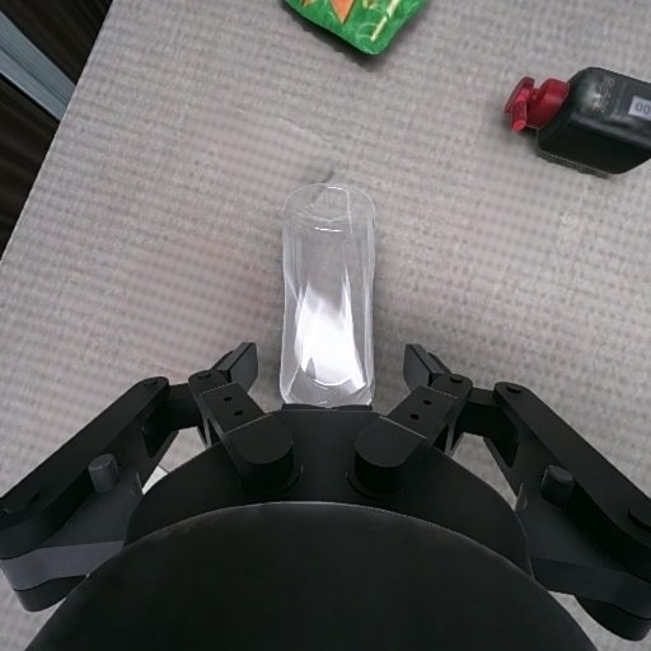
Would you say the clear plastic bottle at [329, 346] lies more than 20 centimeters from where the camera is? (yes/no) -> no
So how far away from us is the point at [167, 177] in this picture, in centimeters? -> about 21.3 centimeters
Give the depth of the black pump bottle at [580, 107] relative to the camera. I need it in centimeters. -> about 17.2 centimeters
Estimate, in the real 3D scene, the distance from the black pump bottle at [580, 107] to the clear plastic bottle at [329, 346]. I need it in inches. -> about 9.2 inches
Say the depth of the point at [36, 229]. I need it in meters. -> about 0.214 meters
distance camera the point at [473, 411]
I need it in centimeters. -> about 9.6 centimeters
